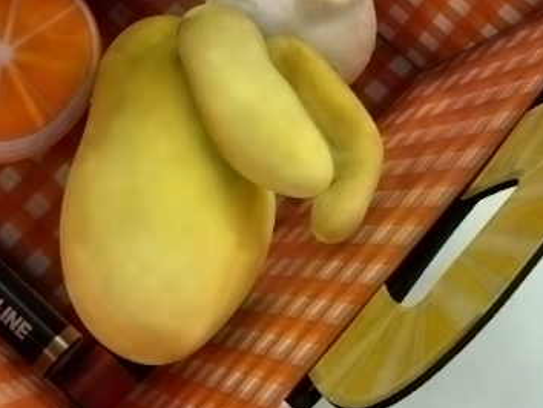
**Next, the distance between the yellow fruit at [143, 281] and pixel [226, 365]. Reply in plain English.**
Straight line: 1.2 inches.

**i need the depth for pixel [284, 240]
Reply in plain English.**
13.8 inches from the camera.

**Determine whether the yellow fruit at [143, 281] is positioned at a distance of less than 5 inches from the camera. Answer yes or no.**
No

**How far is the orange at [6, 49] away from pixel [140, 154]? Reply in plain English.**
That's roughly 2.0 inches.

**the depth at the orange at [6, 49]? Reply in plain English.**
Its depth is about 12.8 inches.

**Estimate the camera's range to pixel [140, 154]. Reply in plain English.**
I'd estimate 11.7 inches.

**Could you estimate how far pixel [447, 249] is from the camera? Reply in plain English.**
Roughly 16.0 inches from the viewpoint.

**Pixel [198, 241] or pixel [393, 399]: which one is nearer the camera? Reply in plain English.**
pixel [393, 399]

